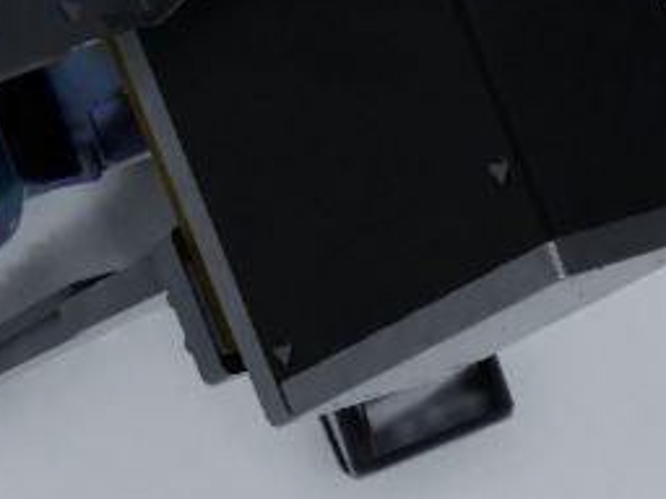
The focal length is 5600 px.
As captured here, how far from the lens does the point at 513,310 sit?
0.853 meters

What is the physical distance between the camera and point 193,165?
0.892 metres

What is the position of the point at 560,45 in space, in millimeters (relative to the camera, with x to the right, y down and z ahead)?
(35, -31, 850)

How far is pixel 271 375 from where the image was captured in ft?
2.917

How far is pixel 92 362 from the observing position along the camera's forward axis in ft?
3.287

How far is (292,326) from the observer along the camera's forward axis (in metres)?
0.883

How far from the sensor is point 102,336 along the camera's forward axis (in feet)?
3.290

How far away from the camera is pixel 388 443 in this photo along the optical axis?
3.188 feet

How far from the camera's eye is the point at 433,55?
0.845m

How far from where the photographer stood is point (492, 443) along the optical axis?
3.294 feet
